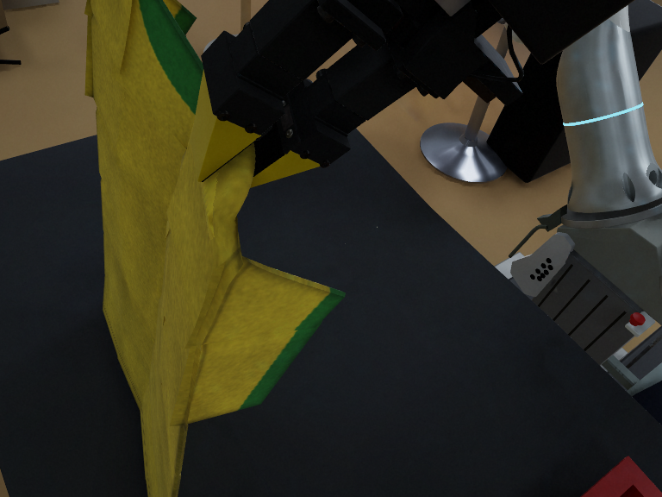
(1) Compared with the point at (538, 231), is the point at (42, 308) farther from the camera? (yes/no)
Solution: no
(2) Is it the case that the point at (540, 3) is closer to the camera than the point at (621, 253)? (yes/no)
Solution: yes
(3) How far does the point at (459, 167) lie from the point of view of this shot, in cm? Reply in plain English.
Solution: About 206.4 cm.
